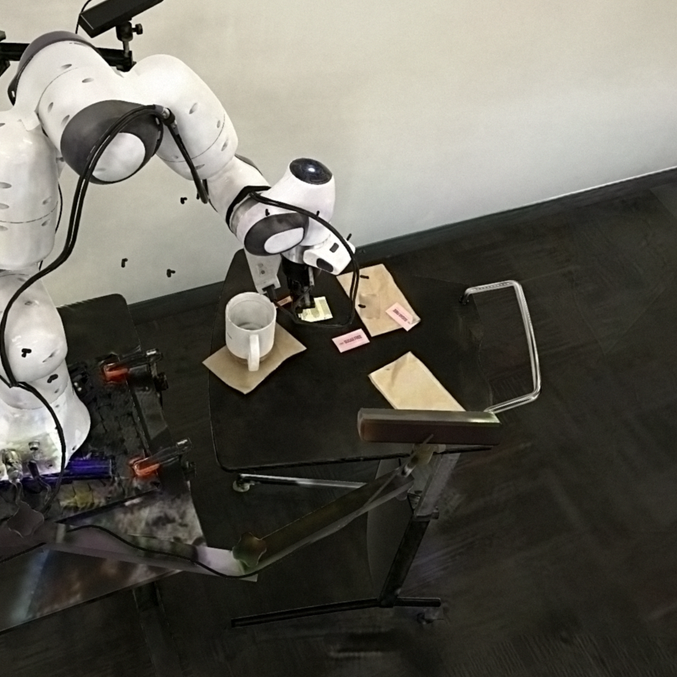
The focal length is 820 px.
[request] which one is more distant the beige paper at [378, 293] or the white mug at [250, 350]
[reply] The beige paper.
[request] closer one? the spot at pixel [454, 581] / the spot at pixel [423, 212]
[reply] The spot at pixel [454, 581].
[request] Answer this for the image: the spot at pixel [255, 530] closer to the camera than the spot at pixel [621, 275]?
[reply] Yes.
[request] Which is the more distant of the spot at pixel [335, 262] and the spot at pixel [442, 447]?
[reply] The spot at pixel [335, 262].
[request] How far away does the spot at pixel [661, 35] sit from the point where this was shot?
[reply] About 2.73 meters.
